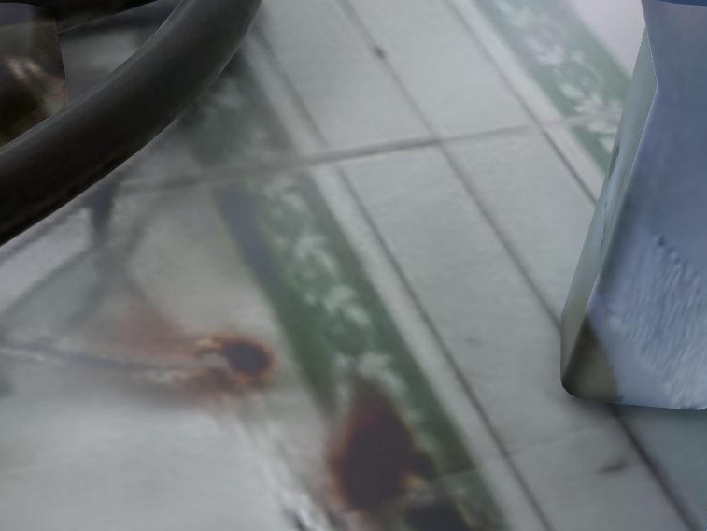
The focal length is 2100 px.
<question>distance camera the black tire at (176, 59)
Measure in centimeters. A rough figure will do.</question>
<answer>65</answer>
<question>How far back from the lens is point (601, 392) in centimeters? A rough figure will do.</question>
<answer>58</answer>
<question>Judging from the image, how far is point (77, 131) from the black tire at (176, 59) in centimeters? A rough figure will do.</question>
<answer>5</answer>
